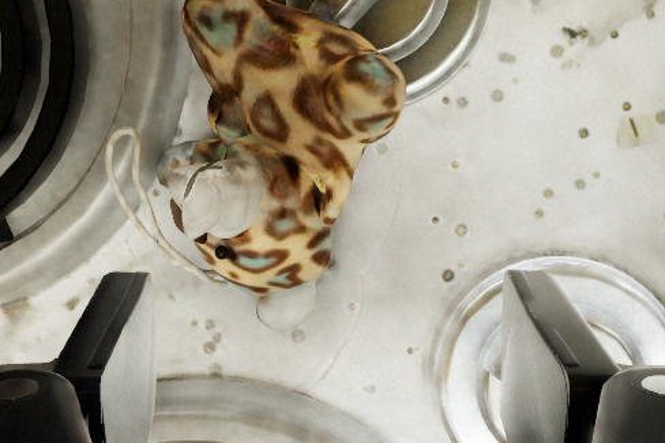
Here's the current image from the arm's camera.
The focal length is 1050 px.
Measured sideways from the fingers, the position of the plush toy at x=331, y=100 is 2 mm to the right.
Along the gripper's pointing direction, the plush toy at x=331, y=100 lies ahead of the fingertips by 52 mm.
The arm's lateral step to align the jaws with the surface at x=251, y=190 is 14 mm to the left.
Depth aside, aligning with the surface at x=515, y=12 needs a move of 42 mm to the right and 39 mm up.
Along where the gripper points, the separation between its tips and the surface at x=515, y=12 is 89 mm.
To point straight at the plush toy at x=331, y=100, the robot's hand shifts in its camera picture up.
